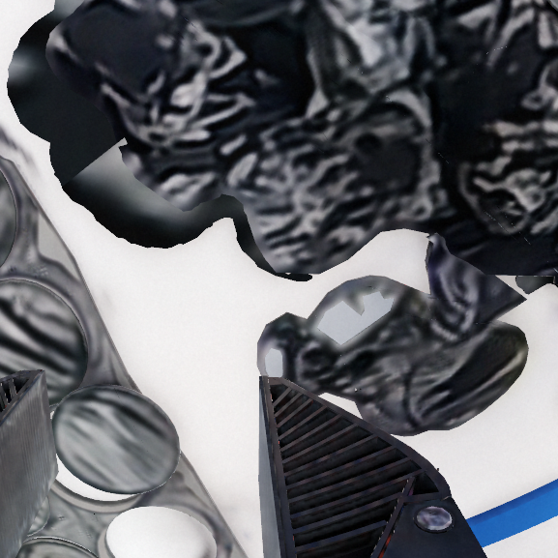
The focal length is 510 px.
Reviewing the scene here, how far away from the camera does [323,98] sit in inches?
4.53

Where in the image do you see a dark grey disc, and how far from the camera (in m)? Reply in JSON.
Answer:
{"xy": [106, 449], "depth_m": 0.139}

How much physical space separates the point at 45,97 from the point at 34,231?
1.42 inches

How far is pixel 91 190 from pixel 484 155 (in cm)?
10.3

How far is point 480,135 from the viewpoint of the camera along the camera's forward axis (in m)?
0.122

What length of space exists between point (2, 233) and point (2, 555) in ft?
0.279

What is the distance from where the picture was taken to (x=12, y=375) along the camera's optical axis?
0.093 m

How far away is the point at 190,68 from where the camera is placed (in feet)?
0.370

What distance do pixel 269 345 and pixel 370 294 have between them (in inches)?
1.20

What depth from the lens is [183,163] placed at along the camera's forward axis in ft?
0.403

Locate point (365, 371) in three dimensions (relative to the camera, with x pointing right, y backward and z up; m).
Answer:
(0.024, -0.141, -0.026)

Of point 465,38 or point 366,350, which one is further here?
point 366,350

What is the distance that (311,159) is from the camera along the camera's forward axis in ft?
0.404

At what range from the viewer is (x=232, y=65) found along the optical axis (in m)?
0.114

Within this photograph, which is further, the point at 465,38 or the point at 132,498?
the point at 132,498

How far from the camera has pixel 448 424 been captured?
0.487ft

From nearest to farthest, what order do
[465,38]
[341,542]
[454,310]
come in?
[341,542]
[465,38]
[454,310]

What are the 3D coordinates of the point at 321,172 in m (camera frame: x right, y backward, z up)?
(0.011, -0.124, 0.026)
